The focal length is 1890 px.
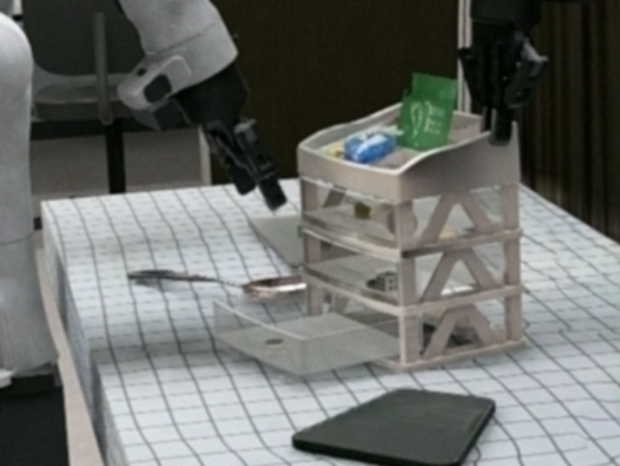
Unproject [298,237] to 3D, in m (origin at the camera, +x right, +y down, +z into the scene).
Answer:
(-0.015, 0.005, 2.529)

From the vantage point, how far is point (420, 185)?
1930mm

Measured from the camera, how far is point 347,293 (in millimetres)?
2025

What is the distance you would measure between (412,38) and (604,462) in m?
1.670

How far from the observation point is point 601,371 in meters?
1.940

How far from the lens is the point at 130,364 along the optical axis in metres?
2.042

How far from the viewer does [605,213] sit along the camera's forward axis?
3.089 meters

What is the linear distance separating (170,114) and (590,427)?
0.542 metres

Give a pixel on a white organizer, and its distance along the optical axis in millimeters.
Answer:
[363, 277], 1995 millimeters

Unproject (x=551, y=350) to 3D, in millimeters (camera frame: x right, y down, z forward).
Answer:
(255, 124, 2019)

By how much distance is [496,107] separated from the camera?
6.400 feet

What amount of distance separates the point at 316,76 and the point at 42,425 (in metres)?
1.452

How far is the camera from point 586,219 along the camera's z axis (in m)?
3.119

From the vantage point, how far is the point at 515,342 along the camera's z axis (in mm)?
2023

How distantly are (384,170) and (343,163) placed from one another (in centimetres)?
6.8
